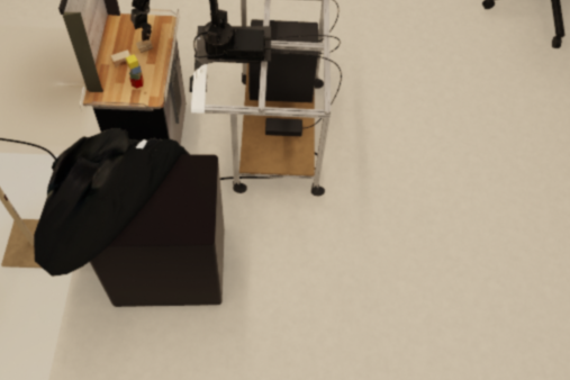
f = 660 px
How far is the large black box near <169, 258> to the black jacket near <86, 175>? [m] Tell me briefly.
Approximately 0.34 meters.
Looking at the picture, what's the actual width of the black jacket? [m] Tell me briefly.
Best guess: 0.43 meters.
